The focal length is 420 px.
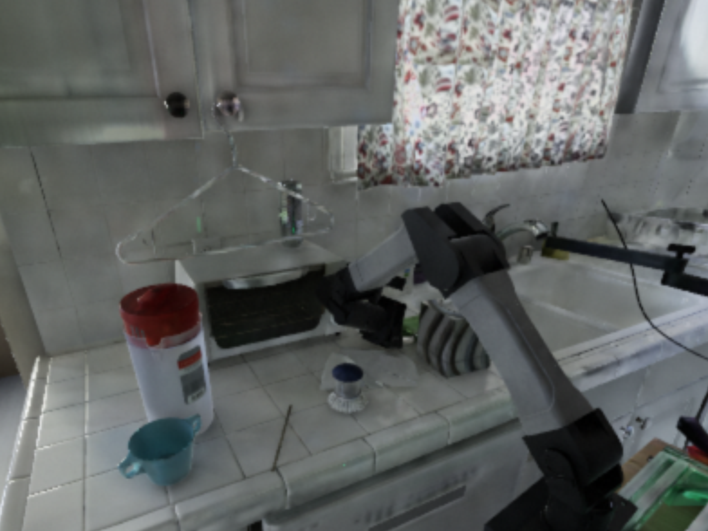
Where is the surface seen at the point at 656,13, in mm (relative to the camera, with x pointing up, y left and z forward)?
(815, -988, 1709)

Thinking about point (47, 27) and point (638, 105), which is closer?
point (47, 27)

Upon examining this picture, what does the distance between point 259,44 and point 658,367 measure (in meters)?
1.170

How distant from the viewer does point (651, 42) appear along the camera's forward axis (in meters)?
1.739

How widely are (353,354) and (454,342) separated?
0.213m

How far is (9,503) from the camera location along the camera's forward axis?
19.63 inches

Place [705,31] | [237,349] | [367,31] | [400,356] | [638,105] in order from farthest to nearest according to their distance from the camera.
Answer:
[638,105] > [705,31] > [400,356] > [237,349] > [367,31]

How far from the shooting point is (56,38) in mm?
566

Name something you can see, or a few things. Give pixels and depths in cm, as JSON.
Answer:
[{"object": "blue cup", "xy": [170, 450], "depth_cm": 61.1}, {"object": "cabinet door", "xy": [277, 31], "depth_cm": 72.7}, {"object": "red lid", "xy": [159, 318], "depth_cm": 57.4}]

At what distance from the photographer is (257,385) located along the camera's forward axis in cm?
81.8

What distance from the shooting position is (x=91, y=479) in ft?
1.818

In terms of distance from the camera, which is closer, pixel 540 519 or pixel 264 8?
pixel 540 519

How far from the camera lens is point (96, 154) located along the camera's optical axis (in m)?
0.871

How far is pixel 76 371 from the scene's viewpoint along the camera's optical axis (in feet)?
2.751

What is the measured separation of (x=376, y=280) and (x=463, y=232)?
0.553ft

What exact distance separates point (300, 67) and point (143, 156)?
421 millimetres

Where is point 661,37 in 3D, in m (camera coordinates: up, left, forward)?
(0.742, -1.015, 1.714)

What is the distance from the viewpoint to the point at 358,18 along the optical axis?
2.620 feet
